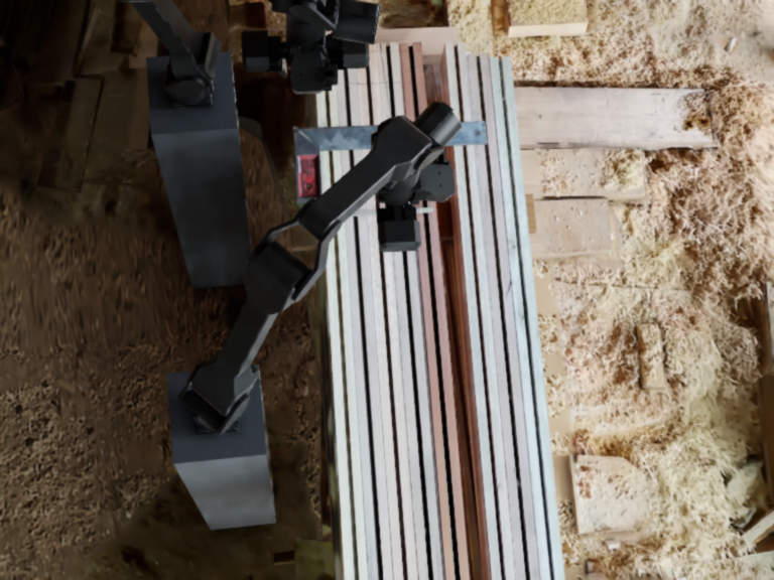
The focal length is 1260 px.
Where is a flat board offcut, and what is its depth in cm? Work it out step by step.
Position in the image: (594, 479)
Opposite edges: (572, 495), (647, 486)
Size in the image = sqrt((647 - 572)^2 + (495 - 486)^2) = 76 px
True size ≈ 13.1 cm
Distance = focal length * true size / size in the image = 1260 * 13.1 / 76 = 217.2 cm
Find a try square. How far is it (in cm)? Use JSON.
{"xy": [306, 157], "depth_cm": 204.8}
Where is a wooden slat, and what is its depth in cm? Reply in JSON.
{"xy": [348, 495], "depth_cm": 189.5}
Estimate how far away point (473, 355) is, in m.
1.973
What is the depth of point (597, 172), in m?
2.289
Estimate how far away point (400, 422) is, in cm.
193.4
